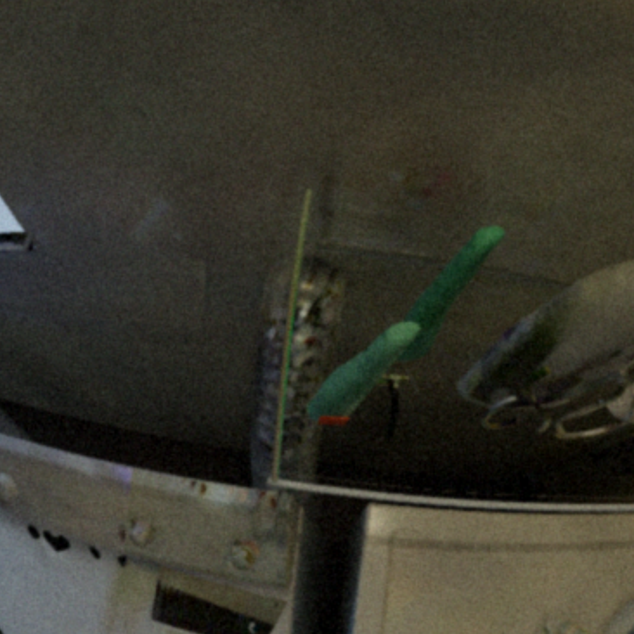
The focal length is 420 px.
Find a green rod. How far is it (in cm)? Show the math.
Position in the image: (366, 373)
Edges: (346, 362), (373, 384)
Size in pixels = √((373 − 346)² + (384 − 362)²) = 35 px
True size ≈ 2.9 cm
Depth = focal length × true size / size in pixels = 420 × 2.9 / 35 = 34.8 cm
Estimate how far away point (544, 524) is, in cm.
66.4
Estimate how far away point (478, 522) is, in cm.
66.2
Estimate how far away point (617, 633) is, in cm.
53.8
